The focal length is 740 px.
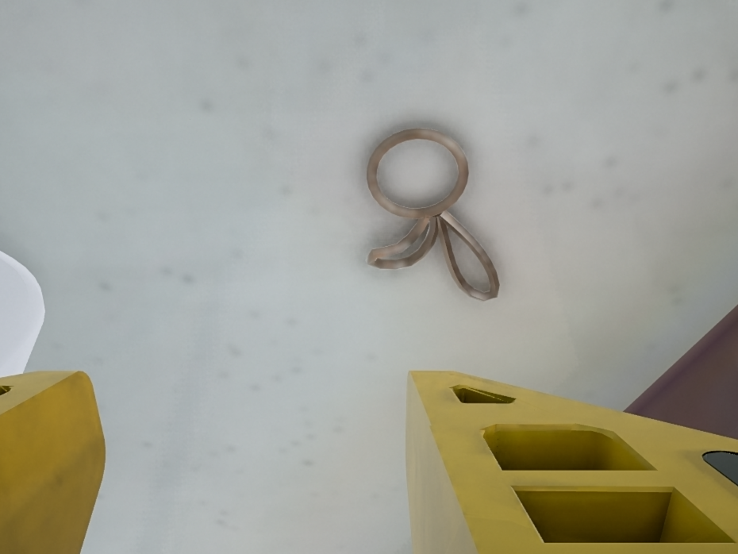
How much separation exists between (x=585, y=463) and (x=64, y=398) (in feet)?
0.174

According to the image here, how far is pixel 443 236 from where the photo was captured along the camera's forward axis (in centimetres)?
15.2

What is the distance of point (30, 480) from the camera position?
72 millimetres

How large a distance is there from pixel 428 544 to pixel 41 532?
0.039 m

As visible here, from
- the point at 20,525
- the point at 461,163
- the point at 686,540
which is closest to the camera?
the point at 686,540

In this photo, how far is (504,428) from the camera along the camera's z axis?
6.3cm

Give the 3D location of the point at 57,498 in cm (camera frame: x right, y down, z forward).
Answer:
(-3.3, 2.3, 7.8)

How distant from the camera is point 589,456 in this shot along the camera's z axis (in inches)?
2.51

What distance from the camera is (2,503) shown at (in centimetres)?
6.7

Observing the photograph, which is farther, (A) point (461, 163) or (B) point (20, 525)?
(A) point (461, 163)

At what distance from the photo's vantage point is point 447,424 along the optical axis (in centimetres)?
6.3

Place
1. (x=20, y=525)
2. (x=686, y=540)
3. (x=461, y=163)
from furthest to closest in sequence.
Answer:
(x=461, y=163)
(x=20, y=525)
(x=686, y=540)

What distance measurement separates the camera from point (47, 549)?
0.076 meters

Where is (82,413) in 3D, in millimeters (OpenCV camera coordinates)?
(-32, 15, 83)

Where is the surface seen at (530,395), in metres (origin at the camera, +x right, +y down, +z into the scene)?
(0.016, 0.011, 0.072)

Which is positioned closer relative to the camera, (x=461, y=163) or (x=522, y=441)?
(x=522, y=441)

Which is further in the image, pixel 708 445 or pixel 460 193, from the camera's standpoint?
pixel 460 193

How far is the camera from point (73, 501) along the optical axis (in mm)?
81

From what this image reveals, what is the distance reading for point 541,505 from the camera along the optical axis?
0.168 ft

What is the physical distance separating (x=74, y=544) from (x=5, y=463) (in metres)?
0.019

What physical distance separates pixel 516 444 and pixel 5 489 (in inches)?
1.81
